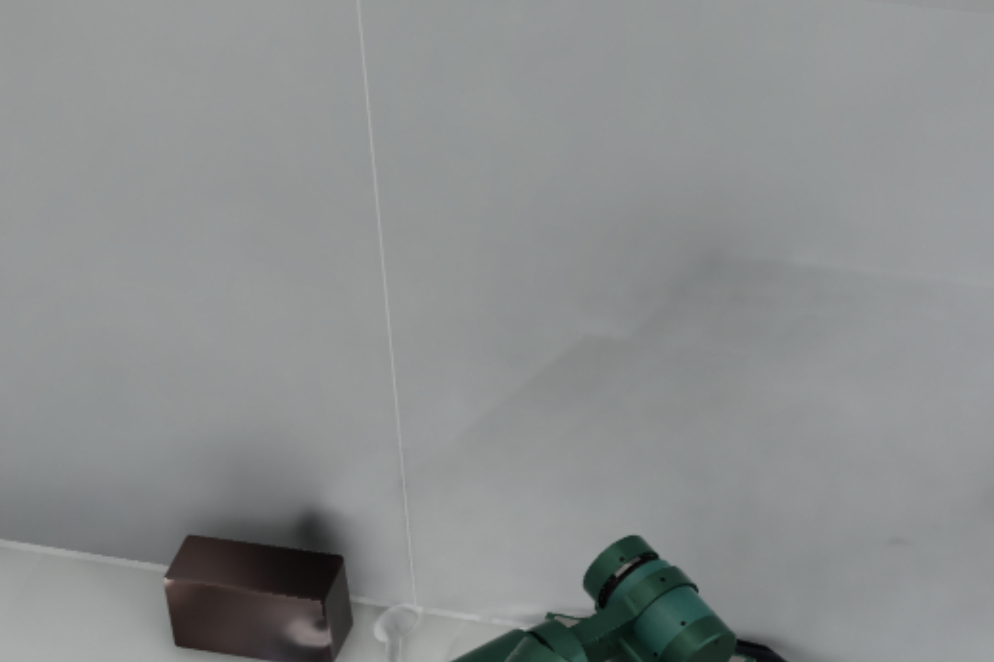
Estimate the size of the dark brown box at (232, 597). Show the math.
Real size ≈ 15.4 cm
Edges: (165, 588), (352, 614)
Size in the image = √((352 - 165)² + (614 - 588)²) = 189 px
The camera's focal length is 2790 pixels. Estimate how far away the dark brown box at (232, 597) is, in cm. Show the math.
Depth = focal length · real size / size in the image = 2790 · 15.4 / 189 = 227.3 cm
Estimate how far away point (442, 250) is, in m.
2.092
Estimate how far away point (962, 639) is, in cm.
219.6
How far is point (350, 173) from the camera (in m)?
2.071
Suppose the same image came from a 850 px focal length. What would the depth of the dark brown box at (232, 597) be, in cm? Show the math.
Depth = focal length · real size / size in the image = 850 · 15.4 / 189 = 69.3 cm
